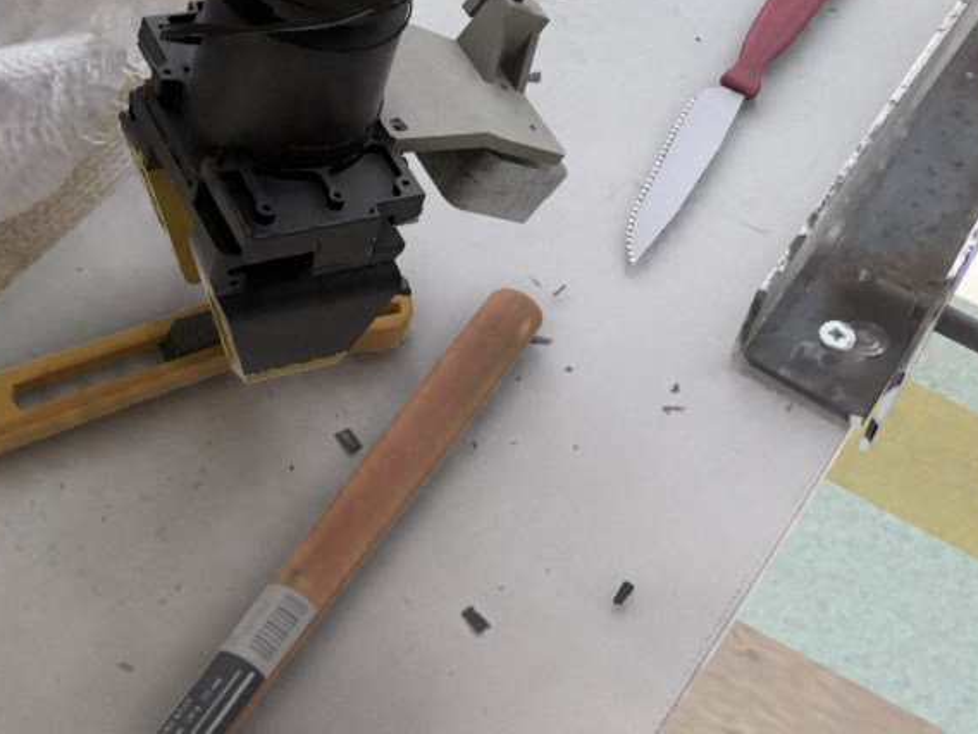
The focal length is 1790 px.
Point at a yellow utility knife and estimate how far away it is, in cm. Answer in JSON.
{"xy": [111, 362], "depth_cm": 59.1}
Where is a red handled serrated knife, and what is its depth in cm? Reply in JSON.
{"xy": [736, 85], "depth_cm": 70.7}
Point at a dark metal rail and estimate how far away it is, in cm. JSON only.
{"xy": [854, 309], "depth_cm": 64.1}
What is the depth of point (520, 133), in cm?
56.7
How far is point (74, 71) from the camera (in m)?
0.594
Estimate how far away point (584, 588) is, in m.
0.563
